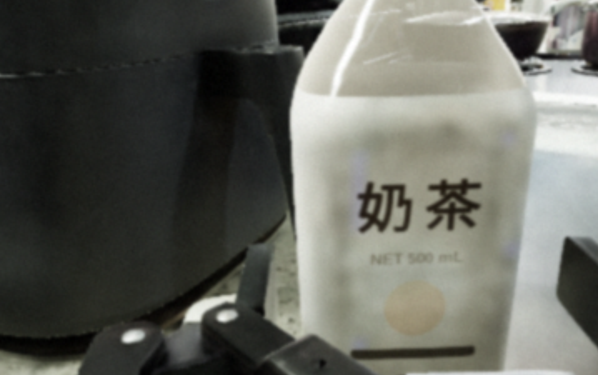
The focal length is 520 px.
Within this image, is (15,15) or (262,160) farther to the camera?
(262,160)

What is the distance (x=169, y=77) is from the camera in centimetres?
28.2

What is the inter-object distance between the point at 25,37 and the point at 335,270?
0.190 meters

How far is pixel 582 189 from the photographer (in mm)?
179

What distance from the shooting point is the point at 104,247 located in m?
0.274

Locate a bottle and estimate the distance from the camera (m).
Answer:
(423, 264), 0.121 m

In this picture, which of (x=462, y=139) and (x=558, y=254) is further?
(x=558, y=254)

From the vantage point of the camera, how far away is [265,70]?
11.26 inches

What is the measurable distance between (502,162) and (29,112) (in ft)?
0.707

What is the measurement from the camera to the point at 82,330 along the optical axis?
0.924 ft

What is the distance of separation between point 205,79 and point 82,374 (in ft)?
0.769

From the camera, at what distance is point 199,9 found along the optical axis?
29.5cm

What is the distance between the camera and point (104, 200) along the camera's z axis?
0.268m

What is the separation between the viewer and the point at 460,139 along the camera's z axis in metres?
0.110

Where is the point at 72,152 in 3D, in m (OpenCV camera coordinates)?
(-0.108, -0.017, 0.255)

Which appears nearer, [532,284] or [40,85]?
[532,284]

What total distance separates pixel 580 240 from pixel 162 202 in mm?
215

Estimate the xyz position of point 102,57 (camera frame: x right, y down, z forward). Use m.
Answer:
(-0.093, -0.061, 0.252)
